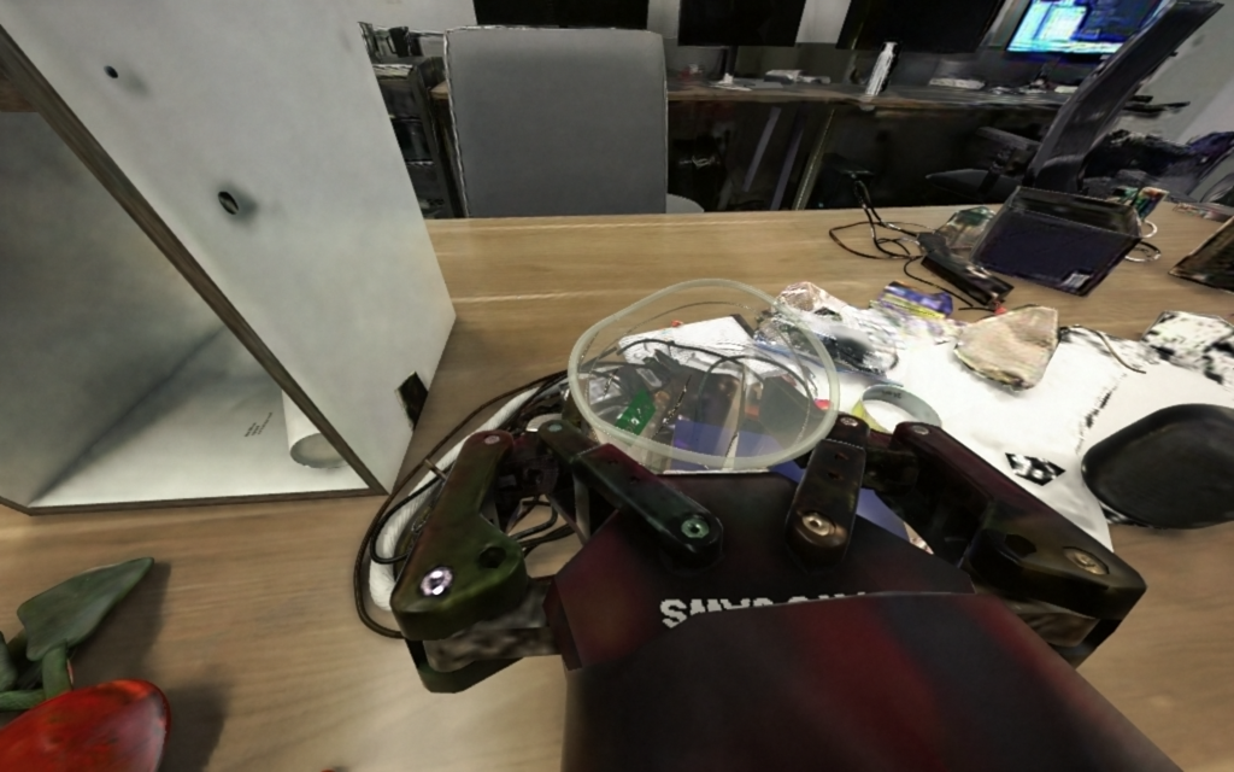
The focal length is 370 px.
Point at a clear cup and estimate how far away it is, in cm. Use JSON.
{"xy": [728, 369], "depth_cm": 18.9}
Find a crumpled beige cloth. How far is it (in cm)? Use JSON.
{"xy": [989, 350], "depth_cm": 49.8}
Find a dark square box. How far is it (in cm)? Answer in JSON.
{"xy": [1098, 235], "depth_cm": 61.3}
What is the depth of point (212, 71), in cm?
20.0
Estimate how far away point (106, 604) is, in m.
0.263
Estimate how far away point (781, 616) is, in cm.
4.1
